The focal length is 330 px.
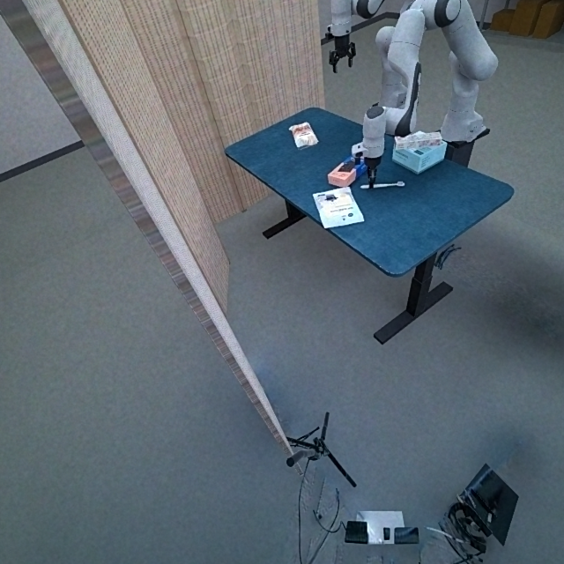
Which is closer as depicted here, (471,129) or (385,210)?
(385,210)

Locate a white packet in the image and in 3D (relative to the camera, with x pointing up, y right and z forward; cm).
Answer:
(330, 207), at (33.3, 21.9, 149.6)

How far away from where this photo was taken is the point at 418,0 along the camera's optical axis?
1.26 m

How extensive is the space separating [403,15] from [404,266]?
92.1 cm

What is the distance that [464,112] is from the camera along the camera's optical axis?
5.135 ft

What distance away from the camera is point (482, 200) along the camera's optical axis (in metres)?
1.39

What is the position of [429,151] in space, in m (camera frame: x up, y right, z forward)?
(0.595, 0.671, 1.519)

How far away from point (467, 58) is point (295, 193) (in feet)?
2.92

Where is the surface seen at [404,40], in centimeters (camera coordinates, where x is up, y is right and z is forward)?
(89.2, 45.3, 123.2)

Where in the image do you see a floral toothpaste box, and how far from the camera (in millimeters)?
[432,137], 1525 millimeters

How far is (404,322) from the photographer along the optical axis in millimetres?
1836

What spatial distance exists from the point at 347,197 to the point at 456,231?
47.9 cm

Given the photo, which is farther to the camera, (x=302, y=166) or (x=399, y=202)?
(x=302, y=166)

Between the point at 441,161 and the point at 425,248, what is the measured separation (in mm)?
604

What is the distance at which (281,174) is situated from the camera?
5.771ft

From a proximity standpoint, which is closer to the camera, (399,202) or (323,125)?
(399,202)

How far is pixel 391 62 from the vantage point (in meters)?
1.28

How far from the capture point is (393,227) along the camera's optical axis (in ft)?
4.49

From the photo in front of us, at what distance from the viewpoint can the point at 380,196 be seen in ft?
4.95
